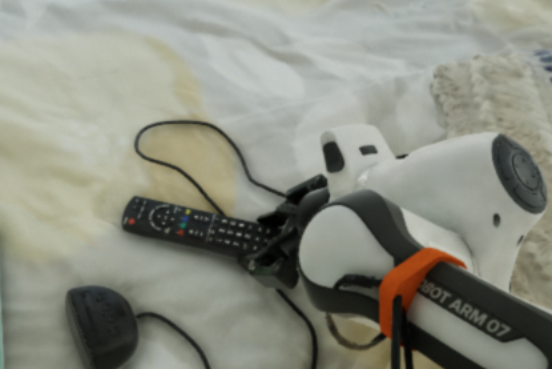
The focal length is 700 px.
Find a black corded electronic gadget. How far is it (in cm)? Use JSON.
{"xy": [105, 339], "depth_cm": 72.4}
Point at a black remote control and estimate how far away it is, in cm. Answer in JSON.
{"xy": [186, 225], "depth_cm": 84.5}
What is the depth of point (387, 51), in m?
1.063
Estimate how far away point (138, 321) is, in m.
0.786
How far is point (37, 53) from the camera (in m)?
1.060
